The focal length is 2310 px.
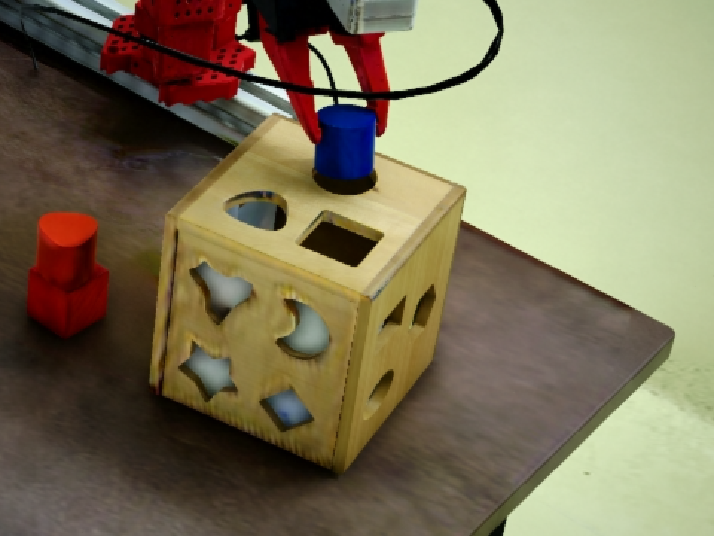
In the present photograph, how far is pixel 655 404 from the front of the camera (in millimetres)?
2672

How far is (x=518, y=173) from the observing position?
3009 millimetres

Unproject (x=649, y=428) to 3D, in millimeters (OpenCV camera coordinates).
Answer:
(334, 183, 2637)

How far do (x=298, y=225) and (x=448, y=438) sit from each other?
7.10 inches

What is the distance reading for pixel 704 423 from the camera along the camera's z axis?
2.66 meters

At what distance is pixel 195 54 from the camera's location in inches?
63.32

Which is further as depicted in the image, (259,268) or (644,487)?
(644,487)

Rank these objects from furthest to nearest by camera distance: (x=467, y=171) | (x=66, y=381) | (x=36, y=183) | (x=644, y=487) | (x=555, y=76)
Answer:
1. (x=555, y=76)
2. (x=467, y=171)
3. (x=644, y=487)
4. (x=36, y=183)
5. (x=66, y=381)

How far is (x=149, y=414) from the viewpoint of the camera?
56.68 inches

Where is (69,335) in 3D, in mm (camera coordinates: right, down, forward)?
(-185, 44, 1487)

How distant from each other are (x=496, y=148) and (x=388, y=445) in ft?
5.36

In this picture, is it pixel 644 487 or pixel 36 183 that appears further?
pixel 644 487

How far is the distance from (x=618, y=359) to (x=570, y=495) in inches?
39.57

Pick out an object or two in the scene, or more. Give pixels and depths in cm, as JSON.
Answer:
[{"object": "wooden box", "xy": [267, 179], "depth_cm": 141.3}, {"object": "red cube", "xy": [82, 313], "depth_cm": 148.6}, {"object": "orange rounded triangle block", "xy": [66, 250], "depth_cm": 144.5}, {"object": "blue cylinder", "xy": [338, 149], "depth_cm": 139.3}]

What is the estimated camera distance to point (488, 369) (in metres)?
1.52

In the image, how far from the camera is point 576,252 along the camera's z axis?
2.89 meters

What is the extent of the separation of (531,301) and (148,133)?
0.31 meters

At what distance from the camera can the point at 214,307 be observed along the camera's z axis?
140.5cm
